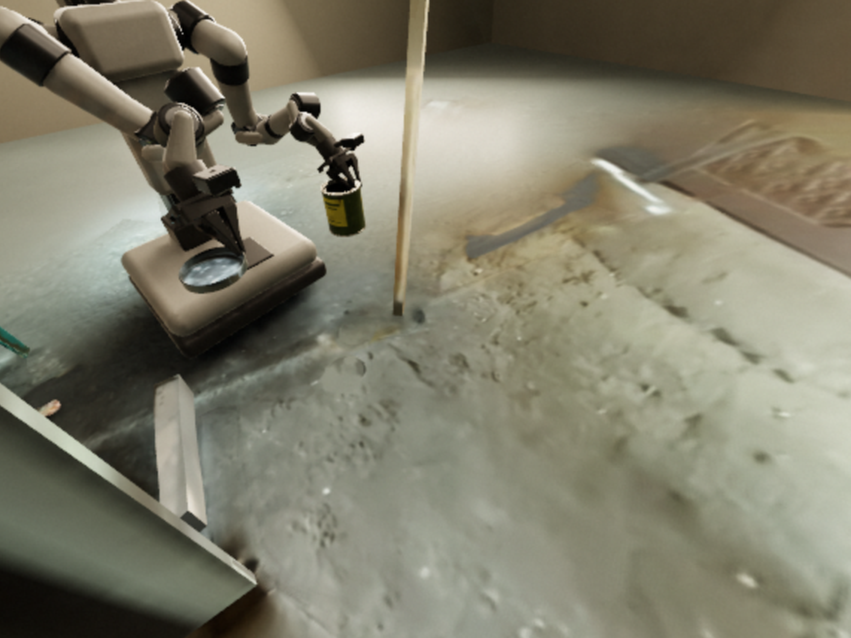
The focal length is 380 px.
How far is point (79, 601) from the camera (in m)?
0.428
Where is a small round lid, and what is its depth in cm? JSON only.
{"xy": [203, 266], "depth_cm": 57.7}
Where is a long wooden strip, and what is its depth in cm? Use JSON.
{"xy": [412, 108], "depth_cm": 84.1}
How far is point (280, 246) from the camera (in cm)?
119.6
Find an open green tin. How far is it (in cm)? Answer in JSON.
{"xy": [348, 206], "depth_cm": 96.2}
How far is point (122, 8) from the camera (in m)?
0.770
